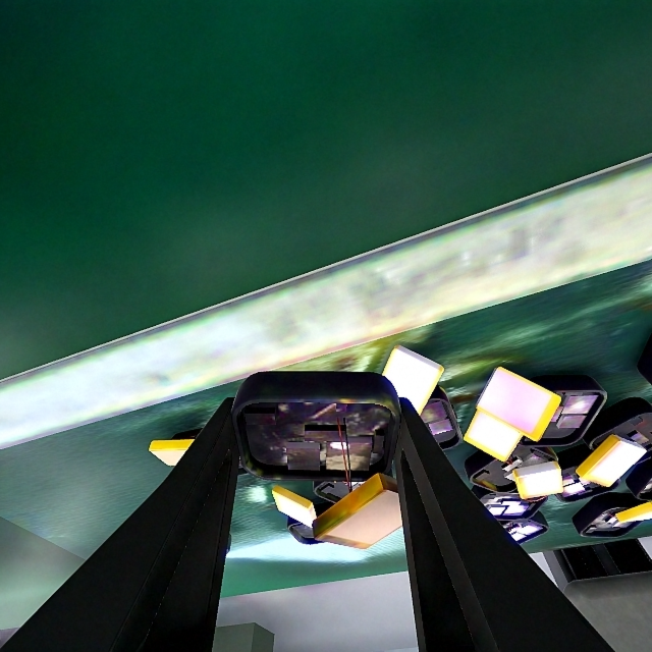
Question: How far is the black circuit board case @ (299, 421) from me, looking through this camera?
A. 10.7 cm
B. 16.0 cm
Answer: A

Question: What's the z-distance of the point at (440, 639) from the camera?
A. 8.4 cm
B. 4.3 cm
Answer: A

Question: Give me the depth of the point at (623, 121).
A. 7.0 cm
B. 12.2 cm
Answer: B

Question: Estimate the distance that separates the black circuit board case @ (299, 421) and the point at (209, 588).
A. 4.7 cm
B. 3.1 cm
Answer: A

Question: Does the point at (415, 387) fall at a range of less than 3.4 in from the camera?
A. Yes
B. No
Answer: B

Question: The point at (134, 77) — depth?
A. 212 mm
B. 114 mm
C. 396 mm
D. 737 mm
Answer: B

